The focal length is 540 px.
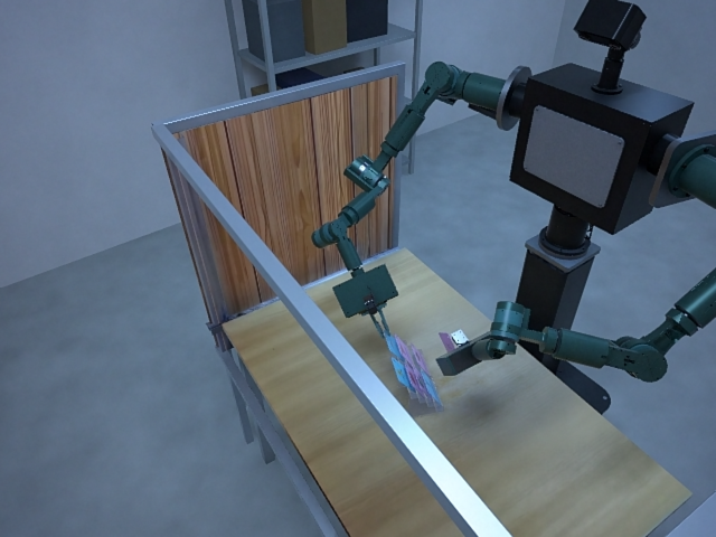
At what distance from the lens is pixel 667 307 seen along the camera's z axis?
2.726m

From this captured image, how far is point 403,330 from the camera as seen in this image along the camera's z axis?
162.1 centimetres

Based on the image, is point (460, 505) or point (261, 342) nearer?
point (460, 505)

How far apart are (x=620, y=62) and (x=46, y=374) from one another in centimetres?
256.4

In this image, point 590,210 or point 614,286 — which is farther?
point 614,286

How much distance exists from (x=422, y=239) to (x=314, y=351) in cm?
176.7

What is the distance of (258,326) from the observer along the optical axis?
1.647 m

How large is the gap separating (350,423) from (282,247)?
616 millimetres

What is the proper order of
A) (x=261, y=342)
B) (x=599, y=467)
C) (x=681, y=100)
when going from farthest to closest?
(x=261, y=342)
(x=599, y=467)
(x=681, y=100)

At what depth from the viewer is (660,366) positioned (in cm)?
101.5

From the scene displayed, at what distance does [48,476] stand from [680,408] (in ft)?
8.431

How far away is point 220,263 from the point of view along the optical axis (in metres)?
1.613

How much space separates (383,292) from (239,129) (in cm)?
57.2

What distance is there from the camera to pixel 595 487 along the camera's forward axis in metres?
1.231

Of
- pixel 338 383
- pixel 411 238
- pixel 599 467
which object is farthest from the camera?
pixel 411 238

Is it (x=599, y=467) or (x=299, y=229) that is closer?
(x=599, y=467)

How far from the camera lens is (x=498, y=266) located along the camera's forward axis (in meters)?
2.998

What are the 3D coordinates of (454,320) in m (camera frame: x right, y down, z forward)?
(0.297, 0.160, 1.650)

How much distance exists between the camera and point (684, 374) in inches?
94.38

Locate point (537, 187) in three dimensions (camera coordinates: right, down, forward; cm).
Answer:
(46.4, -21.0, 138.7)

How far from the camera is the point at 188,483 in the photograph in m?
2.042

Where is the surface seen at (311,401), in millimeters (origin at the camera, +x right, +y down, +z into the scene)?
(-124, 353, 1430)

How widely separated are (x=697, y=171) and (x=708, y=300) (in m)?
0.257
